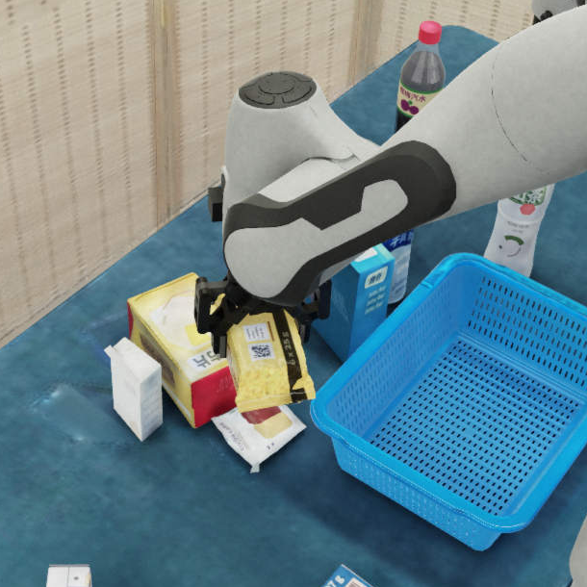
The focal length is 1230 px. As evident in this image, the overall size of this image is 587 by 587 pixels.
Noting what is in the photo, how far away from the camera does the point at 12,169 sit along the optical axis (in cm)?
212.9

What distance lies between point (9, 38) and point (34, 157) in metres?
0.251

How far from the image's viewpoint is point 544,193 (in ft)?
5.053

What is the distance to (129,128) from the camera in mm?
2275

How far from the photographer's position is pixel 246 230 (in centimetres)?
101.4

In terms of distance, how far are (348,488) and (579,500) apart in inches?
10.44

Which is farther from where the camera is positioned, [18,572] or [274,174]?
[18,572]

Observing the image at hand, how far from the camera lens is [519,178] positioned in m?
0.881

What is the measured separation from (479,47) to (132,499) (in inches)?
41.66

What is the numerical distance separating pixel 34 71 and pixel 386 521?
1050 mm

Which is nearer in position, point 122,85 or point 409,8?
point 122,85

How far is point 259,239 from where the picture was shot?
3.301 feet

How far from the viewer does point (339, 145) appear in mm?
1066

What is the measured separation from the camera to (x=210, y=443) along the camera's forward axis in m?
1.439

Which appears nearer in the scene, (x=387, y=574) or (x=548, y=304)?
(x=387, y=574)

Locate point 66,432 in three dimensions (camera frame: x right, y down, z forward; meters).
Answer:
(-0.264, 0.162, 1.436)

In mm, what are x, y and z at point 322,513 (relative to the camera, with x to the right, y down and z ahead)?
(33, 246, 1379)
